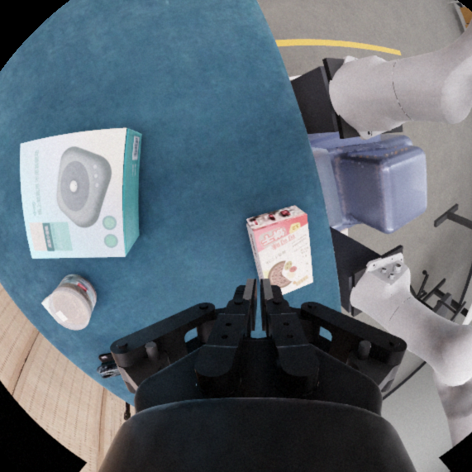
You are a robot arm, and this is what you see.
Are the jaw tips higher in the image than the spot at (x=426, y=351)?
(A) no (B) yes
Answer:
(B) yes
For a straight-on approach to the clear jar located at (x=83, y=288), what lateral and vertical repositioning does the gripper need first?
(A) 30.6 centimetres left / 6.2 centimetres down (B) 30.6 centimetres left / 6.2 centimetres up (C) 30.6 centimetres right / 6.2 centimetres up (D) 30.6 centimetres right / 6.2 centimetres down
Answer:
(A) 30.6 centimetres left / 6.2 centimetres down
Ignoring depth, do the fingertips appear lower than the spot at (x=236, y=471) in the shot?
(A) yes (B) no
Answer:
(B) no
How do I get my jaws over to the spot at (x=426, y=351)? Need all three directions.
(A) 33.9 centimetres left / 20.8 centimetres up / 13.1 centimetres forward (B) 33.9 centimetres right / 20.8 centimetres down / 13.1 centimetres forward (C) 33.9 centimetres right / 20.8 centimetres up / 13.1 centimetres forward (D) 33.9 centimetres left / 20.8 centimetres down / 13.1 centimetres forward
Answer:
(B) 33.9 centimetres right / 20.8 centimetres down / 13.1 centimetres forward
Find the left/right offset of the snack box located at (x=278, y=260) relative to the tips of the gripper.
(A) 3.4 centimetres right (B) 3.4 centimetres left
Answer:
(A) 3.4 centimetres right
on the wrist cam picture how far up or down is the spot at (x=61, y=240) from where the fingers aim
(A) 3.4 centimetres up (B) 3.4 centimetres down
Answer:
(A) 3.4 centimetres up
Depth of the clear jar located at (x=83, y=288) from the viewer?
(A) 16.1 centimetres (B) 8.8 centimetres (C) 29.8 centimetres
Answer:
(C) 29.8 centimetres
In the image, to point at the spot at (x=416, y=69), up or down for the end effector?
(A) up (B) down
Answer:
(A) up
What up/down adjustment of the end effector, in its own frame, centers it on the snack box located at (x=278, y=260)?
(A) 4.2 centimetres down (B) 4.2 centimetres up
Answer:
(A) 4.2 centimetres down
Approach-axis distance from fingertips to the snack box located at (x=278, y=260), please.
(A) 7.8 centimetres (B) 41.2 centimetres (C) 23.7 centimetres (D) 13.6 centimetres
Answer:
(C) 23.7 centimetres
